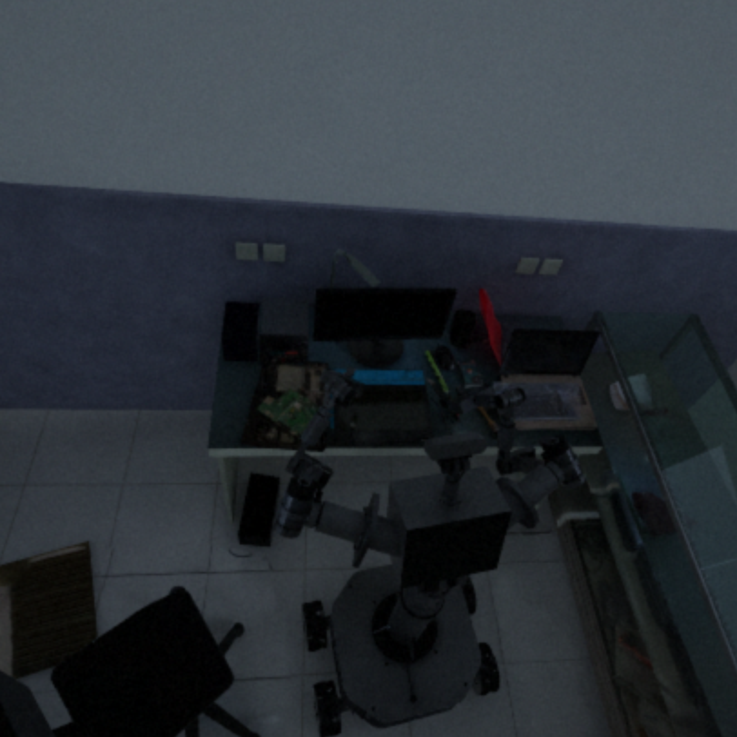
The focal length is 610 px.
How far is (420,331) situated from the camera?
93.10 inches

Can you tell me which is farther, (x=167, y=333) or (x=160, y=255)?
(x=167, y=333)

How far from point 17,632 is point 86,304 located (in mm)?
1297

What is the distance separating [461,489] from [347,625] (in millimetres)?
969

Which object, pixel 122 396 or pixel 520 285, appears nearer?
pixel 520 285

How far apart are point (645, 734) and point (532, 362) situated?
57.28 inches

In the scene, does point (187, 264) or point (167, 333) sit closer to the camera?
point (187, 264)

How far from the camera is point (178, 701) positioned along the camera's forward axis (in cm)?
203.2

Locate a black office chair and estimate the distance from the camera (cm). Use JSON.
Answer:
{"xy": [124, 721], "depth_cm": 198.8}

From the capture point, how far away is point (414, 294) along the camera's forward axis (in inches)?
85.48

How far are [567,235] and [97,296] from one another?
6.071 feet

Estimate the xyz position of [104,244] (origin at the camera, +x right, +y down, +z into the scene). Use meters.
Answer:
(-0.943, -0.450, 2.231)

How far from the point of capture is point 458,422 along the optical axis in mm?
2281

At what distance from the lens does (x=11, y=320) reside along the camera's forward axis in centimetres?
253.1

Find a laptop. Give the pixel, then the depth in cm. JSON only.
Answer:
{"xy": [560, 365], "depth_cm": 241.1}

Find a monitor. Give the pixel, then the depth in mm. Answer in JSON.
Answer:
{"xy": [407, 314], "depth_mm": 2267}

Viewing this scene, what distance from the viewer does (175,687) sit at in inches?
80.92

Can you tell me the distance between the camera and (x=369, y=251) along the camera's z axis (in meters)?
2.32

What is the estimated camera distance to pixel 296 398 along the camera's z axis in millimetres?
2230

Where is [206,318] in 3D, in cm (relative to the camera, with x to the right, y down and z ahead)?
(-67.3, -21.2, 258.0)
